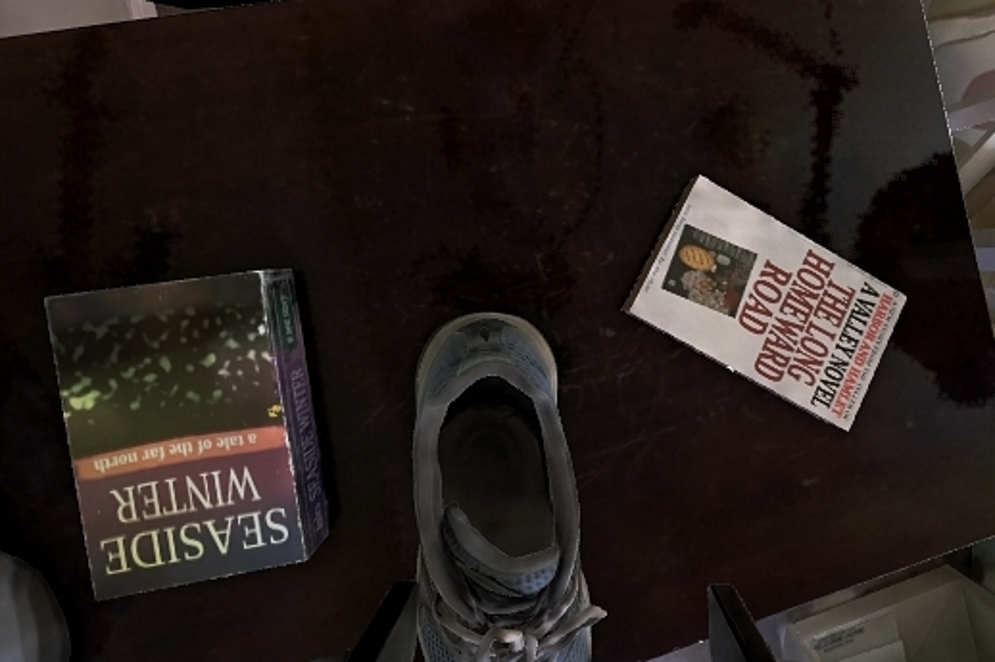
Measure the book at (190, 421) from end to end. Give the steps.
Actual size ≈ 16.6 cm
Edge pixels: (167, 282), (216, 577)
Size in pixels = √((216 - 167)² + (577 - 282)²) = 299 px
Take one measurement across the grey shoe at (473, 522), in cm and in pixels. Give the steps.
Actual size ≈ 7.3 cm
Edge pixels: (417, 524), (579, 520)
Size in pixels = √((579 - 417)² + (524 - 520)²) = 162 px
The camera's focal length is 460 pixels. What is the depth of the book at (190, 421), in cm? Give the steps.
Distance from the camera = focal length × actual size / size in pixels = 460 × 16.6 / 299 = 25.5 cm
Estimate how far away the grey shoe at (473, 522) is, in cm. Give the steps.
Distance from the camera = focal length × actual size / size in pixels = 460 × 7.3 / 162 = 20.7 cm
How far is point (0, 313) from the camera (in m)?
0.269
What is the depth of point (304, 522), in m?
0.266
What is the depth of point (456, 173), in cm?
30.7
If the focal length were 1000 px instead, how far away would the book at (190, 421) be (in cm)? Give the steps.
Distance from the camera = focal length × actual size / size in pixels = 1000 × 16.6 / 299 = 55.5 cm
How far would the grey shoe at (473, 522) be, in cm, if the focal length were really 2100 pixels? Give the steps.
Distance from the camera = focal length × actual size / size in pixels = 2100 × 7.3 / 162 = 94.6 cm
